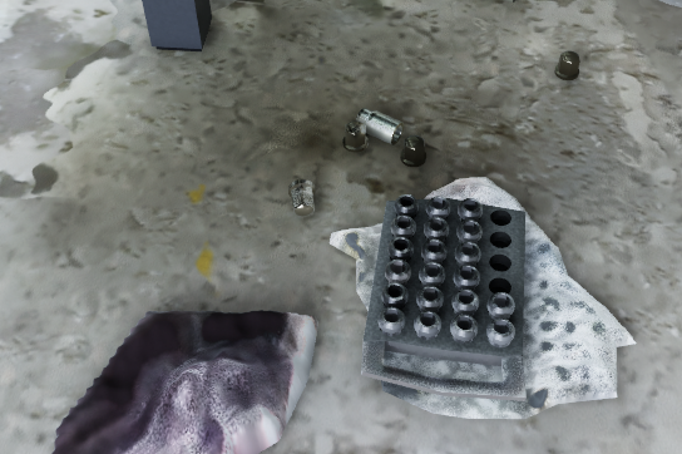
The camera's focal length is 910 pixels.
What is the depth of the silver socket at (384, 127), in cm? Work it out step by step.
True span: about 4.7 cm
Opposite edges: (357, 115), (401, 135)
Span in the image = sqrt((401 - 357)^2 + (135 - 115)^2) = 48 px
Depth = focal length * true span / span in the image = 910 * 4.7 / 48 = 89.1 cm
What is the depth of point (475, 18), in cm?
102.2
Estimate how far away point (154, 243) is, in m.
0.816
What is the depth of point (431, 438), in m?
0.688
